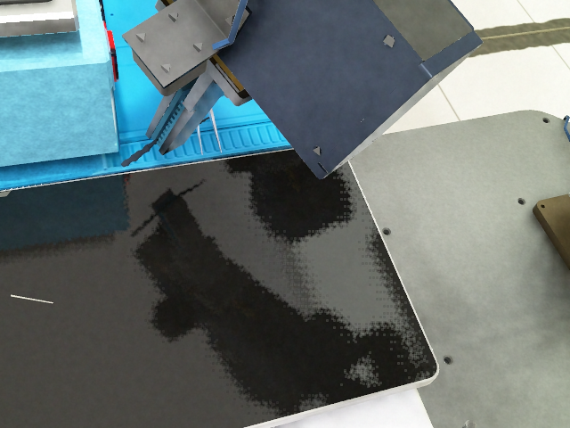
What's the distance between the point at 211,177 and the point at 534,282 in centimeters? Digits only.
63
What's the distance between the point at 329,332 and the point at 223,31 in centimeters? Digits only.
17
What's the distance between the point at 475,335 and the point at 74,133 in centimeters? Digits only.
62
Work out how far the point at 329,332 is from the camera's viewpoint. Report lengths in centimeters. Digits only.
34
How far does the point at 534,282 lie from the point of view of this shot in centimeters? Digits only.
87
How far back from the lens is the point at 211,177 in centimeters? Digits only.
39
